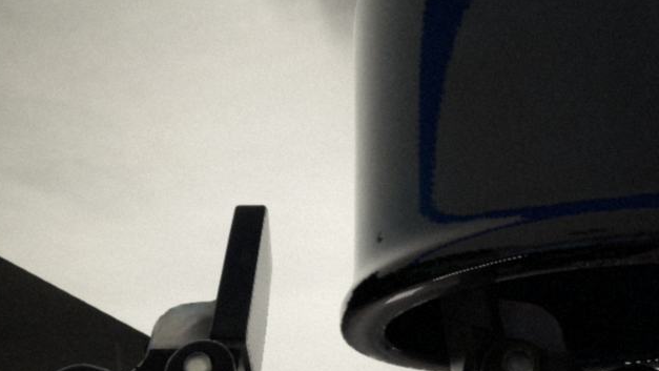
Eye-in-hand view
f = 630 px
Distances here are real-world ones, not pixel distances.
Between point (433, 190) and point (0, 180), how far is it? 22.6 cm
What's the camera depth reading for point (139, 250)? Point (139, 250) sits about 34.7 cm away.
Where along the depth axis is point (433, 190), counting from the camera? It's roughly 11.2 cm from the lens.
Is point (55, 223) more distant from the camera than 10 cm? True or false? true
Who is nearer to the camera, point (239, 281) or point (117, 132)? Point (239, 281) is nearer.
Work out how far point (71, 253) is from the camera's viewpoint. Its depth is about 35.2 cm.
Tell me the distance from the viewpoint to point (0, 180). Maybe 27.3 cm.
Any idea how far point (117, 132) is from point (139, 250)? I'd say 12.5 cm.
